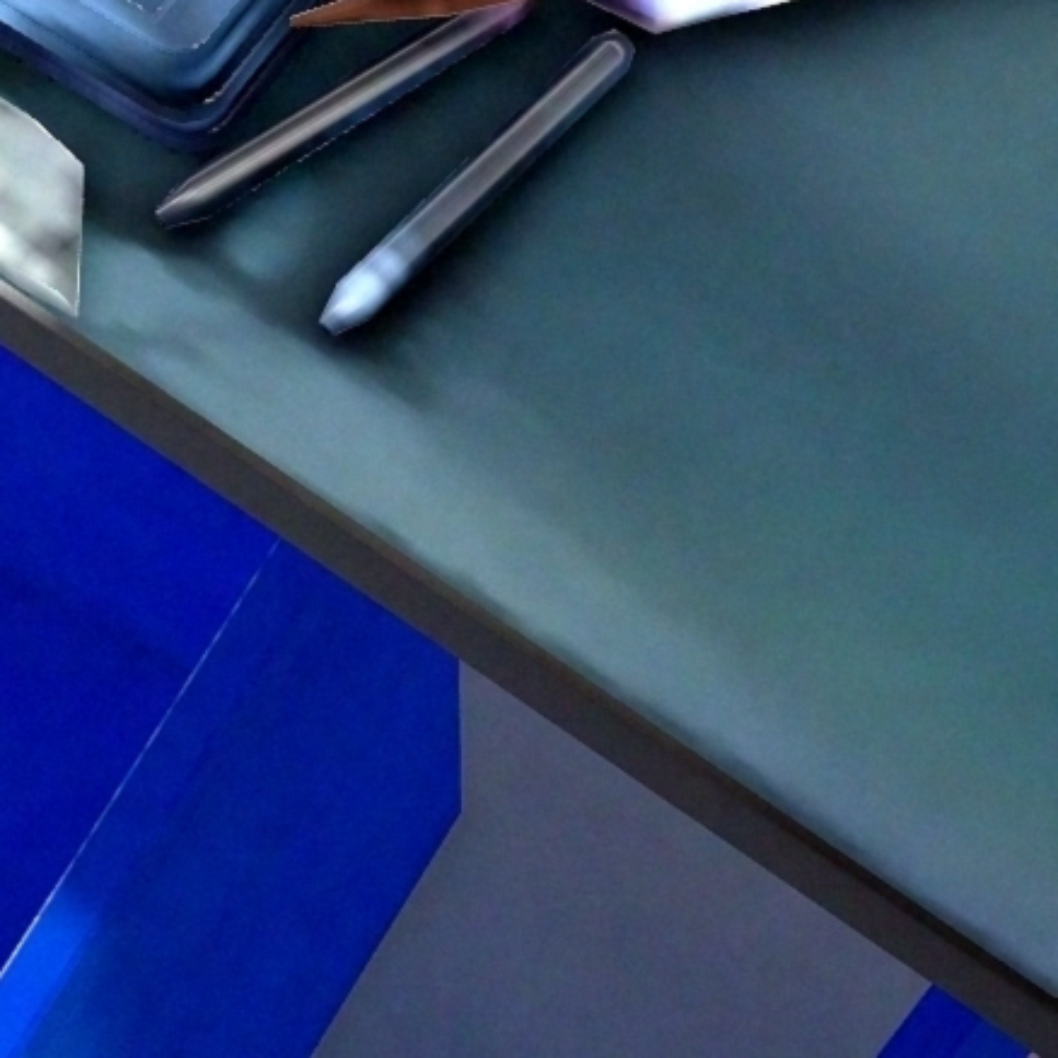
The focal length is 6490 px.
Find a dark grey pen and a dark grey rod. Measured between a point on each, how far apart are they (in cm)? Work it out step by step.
Dark grey pen: at (283, 153), depth: about 125.6 cm
Dark grey rod: at (484, 175), depth: about 124.9 cm
Difference in the image plane: about 3.9 cm
Depth difference = 125.6 - 124.9 = 0.7 cm
Total distance = sqrt(difference in the image plane^2 + depth difference^2) = sqrt(3.9^2 + 0.7^2) = 4.0 cm
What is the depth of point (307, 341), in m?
1.248
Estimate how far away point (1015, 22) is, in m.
1.265
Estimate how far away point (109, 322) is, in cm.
125.4
